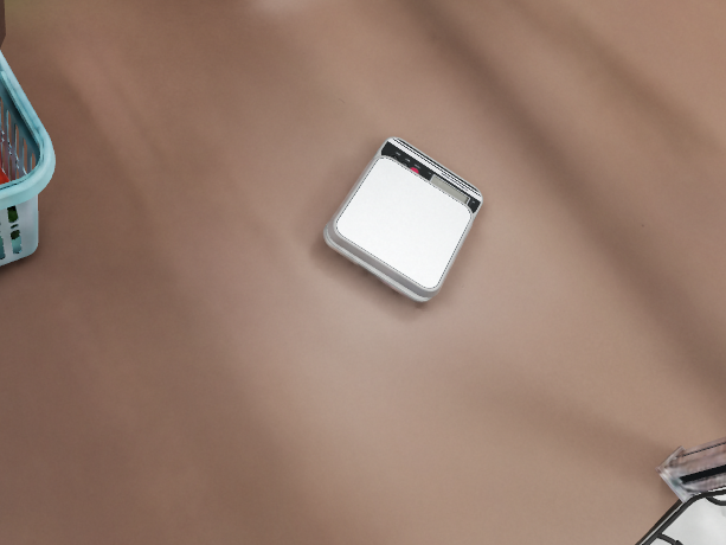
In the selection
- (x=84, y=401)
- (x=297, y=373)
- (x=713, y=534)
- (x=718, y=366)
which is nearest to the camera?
(x=84, y=401)

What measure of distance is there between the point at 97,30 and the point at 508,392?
657 millimetres

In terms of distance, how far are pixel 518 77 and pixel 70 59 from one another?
63.2 centimetres

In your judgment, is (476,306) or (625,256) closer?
(476,306)

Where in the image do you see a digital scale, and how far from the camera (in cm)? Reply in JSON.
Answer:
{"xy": [406, 237], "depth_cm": 81.2}

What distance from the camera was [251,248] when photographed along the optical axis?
2.554 feet

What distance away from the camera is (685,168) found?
1108 millimetres

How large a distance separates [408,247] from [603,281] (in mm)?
295

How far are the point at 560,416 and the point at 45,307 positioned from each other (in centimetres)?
57.6

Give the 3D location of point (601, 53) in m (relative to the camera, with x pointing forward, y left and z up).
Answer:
(1.173, -0.372, 0.344)

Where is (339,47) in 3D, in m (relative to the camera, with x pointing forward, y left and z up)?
(0.977, 0.036, 0.306)

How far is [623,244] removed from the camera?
98.7 centimetres

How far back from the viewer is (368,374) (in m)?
0.756

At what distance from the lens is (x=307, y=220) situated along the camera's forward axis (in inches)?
32.39

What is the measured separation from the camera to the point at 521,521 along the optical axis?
2.424 feet

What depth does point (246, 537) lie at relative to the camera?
0.630 metres

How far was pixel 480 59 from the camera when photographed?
3.498 feet
